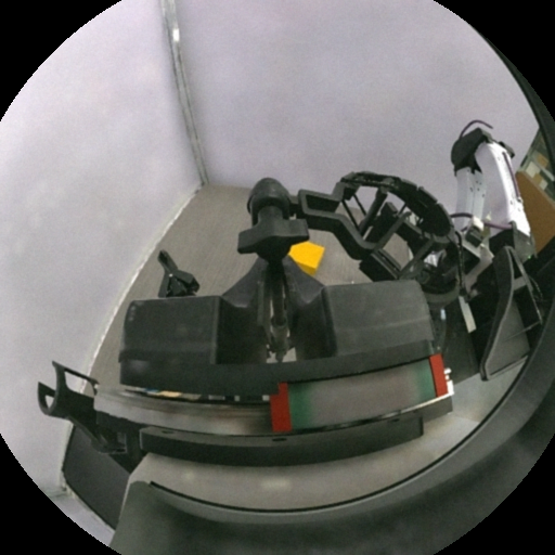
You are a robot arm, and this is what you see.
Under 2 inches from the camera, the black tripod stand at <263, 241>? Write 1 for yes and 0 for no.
0
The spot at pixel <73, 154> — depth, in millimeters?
254 millimeters
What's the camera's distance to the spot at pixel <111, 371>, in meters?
0.380 meters
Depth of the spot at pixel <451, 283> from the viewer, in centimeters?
9.9 centimeters
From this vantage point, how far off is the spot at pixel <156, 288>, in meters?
0.496 meters
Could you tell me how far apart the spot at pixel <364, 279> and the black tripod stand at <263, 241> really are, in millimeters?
468 millimeters
